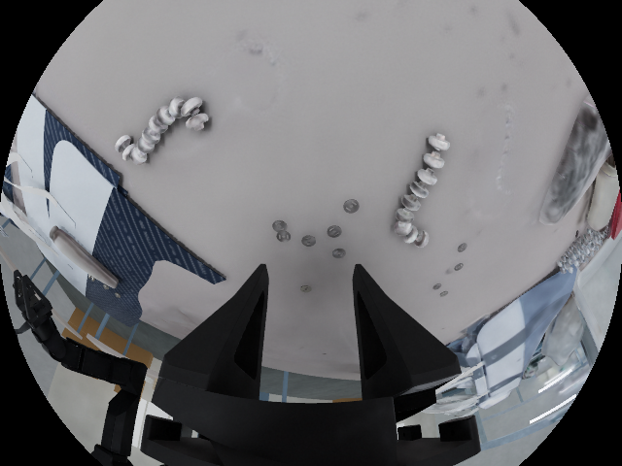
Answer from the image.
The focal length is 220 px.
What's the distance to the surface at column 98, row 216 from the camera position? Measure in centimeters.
16.3 centimeters

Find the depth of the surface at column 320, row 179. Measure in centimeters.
15.1 centimeters

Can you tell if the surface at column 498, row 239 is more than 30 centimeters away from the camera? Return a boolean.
false

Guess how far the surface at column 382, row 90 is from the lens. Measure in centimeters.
10.9 centimeters

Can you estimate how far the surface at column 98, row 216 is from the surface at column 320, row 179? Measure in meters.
0.255 meters

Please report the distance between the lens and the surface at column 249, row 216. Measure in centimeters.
17.2 centimeters

